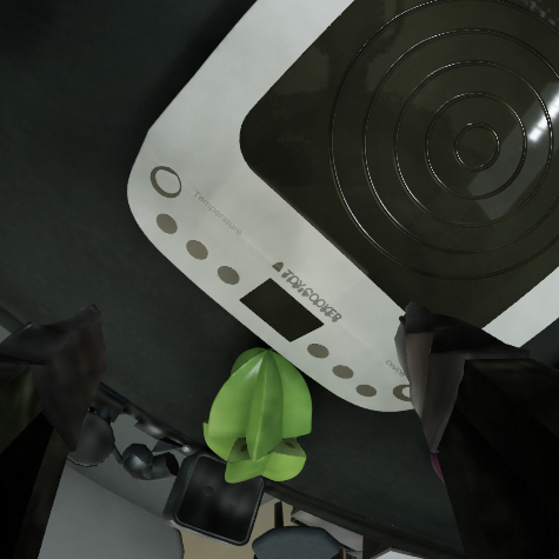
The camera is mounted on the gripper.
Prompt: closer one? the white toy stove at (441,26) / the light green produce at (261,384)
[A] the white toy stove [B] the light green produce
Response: A

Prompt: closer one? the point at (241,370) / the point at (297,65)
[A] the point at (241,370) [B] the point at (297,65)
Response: B

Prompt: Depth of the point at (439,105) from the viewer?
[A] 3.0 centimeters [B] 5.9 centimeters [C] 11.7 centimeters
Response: C

